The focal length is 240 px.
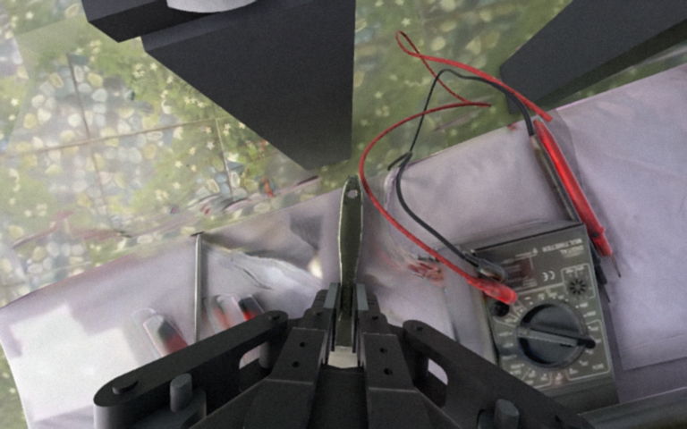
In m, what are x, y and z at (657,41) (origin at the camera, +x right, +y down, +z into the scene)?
(0.524, -0.288, 0.394)

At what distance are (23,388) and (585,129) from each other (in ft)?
1.348

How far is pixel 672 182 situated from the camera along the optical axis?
14.5 cm

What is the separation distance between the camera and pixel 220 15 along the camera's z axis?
0.490 ft

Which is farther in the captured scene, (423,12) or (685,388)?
(423,12)

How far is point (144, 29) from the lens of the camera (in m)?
0.147

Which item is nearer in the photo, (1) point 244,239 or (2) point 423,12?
(1) point 244,239

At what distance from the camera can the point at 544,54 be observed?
0.542m

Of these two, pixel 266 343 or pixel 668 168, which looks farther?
pixel 668 168

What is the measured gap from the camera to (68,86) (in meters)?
0.739

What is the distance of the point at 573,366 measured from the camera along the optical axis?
136 millimetres

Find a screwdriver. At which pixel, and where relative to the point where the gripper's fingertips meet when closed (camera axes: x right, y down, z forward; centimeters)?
(197, 287), offset (-9.6, -0.7, 0.9)

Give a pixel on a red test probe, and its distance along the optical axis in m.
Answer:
[564,170], 0.143 m

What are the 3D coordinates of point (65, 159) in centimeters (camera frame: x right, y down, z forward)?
(-88.9, -17.6, 75.7)

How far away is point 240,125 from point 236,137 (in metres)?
0.037

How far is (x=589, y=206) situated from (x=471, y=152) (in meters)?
0.076

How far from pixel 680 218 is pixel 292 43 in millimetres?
282

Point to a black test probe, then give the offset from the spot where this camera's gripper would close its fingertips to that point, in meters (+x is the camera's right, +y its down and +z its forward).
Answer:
[556, 192], offset (0.128, -0.067, 0.000)

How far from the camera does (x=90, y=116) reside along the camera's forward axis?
2.440 feet

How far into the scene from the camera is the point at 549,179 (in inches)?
5.65
